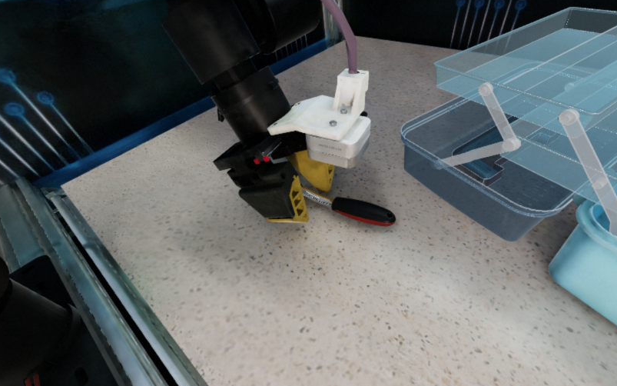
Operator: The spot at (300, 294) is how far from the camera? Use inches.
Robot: 9.6 inches.
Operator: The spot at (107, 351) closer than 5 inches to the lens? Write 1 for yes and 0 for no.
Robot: 0
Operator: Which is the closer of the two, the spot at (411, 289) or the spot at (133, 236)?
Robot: The spot at (411, 289).
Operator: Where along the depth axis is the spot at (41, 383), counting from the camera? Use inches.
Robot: 8.4 inches.
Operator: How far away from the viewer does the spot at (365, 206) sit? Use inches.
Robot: 11.1 inches.
